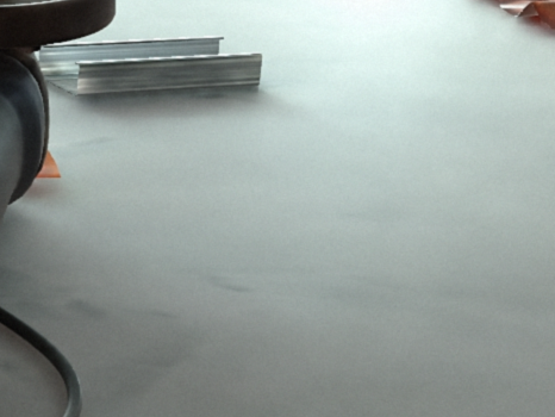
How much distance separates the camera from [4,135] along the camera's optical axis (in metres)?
1.202

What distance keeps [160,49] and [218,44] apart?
0.129 ft

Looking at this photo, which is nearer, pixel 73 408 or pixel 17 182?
pixel 73 408

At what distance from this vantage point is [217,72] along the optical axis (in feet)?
5.064

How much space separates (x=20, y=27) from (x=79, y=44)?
0.299 m

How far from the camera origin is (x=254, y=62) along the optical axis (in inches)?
61.22

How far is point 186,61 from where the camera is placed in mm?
1530

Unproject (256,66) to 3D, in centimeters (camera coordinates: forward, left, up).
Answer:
(155.7, 1.2, 8.1)

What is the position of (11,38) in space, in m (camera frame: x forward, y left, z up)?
(1.240, 0.121, 0.077)

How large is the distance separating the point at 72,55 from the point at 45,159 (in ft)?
0.717

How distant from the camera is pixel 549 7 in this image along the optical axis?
1.792 metres

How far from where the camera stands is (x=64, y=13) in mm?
1250

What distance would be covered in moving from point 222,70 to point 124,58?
0.195ft

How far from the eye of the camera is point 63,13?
124.9cm

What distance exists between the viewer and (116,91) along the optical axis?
1.511m

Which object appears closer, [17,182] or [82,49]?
[17,182]
